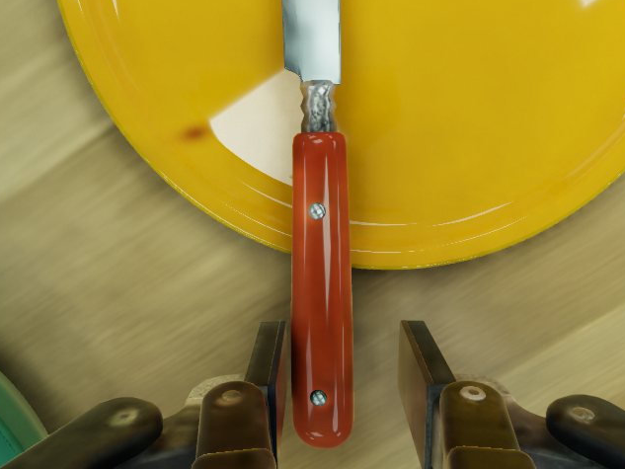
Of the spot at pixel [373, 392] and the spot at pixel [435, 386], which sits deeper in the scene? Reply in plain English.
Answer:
Probably the spot at pixel [373, 392].
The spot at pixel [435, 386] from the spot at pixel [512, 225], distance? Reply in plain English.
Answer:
About 5.9 cm.
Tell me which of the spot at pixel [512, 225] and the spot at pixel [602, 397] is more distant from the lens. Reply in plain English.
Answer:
The farther one is the spot at pixel [602, 397].
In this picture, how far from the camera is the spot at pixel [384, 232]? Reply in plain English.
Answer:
14.3 cm or so.
